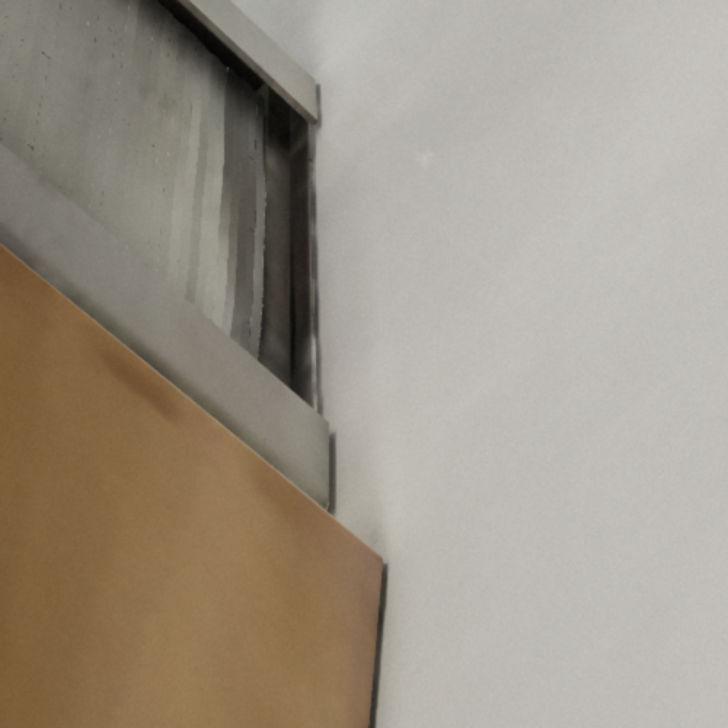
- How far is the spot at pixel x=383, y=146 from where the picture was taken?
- Roughly 38.1 cm from the viewpoint.
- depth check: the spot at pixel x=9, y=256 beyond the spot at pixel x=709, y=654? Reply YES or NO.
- YES
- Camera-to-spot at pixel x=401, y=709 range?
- Close to 26.1 cm.
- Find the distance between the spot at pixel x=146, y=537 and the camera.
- I'd estimate 25.4 cm.
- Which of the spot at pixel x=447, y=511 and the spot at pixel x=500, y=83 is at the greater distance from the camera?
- The more distant is the spot at pixel x=500, y=83.
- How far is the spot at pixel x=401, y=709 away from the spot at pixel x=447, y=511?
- Close to 2.8 cm.
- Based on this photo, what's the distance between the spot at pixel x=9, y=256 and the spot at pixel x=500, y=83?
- It's about 10.9 cm.
